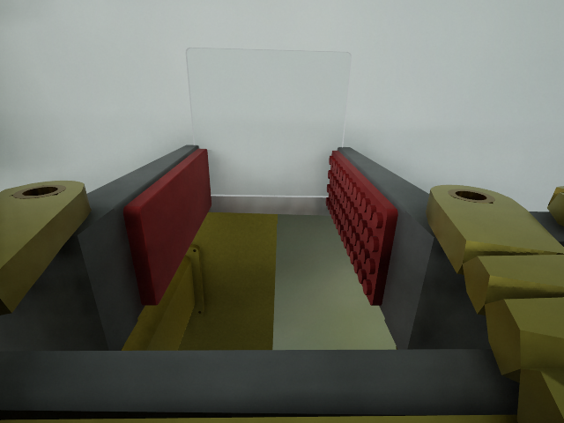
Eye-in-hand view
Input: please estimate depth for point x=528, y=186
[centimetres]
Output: 11.2 cm
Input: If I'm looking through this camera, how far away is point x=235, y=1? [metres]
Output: 0.089 m
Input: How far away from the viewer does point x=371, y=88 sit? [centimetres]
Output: 9.8 cm
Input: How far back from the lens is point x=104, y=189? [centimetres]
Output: 5.7 cm
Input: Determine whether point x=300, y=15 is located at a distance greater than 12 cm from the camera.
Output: No
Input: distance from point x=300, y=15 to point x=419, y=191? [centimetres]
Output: 6.7 cm
